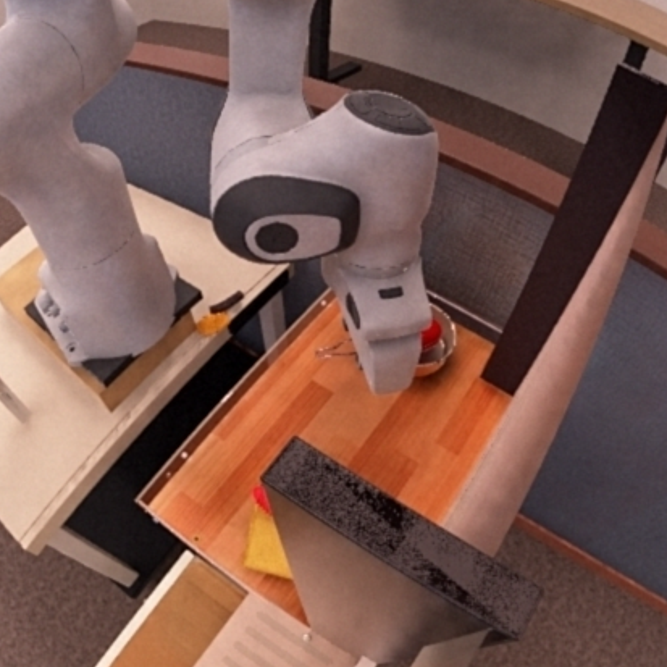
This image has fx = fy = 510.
Need depth of the surface at x=49, y=364 from the camera. Give it in cm.
63.6 cm

Depth reading at the surface at x=440, y=635? Give it in cm.
11.0 cm

Which sits closer to the camera, the surface at x=167, y=281 or the surface at x=239, y=239, in this frame?
the surface at x=239, y=239

Depth reading at the surface at x=209, y=91? Give it in cm.
65.7 cm

